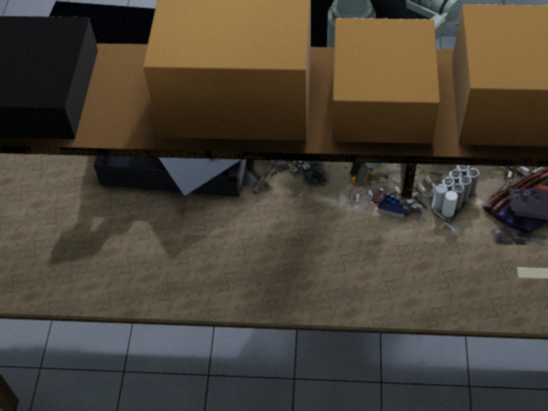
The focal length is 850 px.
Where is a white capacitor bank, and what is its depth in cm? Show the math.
Position in the image: (457, 193)
Opposite edges: (435, 215), (471, 167)
Apparent span = √((471 - 435)² + (215 - 167)²) = 60 px
Actual span ≈ 17.3 cm
Distance from the camera = focal length × actual span / apparent span = 850 × 17.3 / 60 = 245.1 cm
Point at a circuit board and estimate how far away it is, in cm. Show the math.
Position in the image: (396, 208)
Opposite edges: (371, 199), (403, 207)
Apparent span = √((403 - 371)² + (207 - 199)²) = 33 px
Actual span ≈ 9.4 cm
Distance from the camera = focal length × actual span / apparent span = 850 × 9.4 / 33 = 242.1 cm
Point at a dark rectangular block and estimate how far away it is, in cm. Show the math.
Position in the image: (537, 206)
Opposite edges: (527, 216), (529, 188)
Apparent span = √((529 - 527)² + (216 - 188)²) = 28 px
Actual span ≈ 8.5 cm
Distance from the camera = focal length × actual span / apparent span = 850 × 8.5 / 28 = 258.0 cm
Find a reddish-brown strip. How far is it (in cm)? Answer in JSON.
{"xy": [497, 211], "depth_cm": 246.3}
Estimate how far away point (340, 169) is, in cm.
259.6
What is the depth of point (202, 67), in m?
1.55
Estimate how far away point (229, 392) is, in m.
3.00
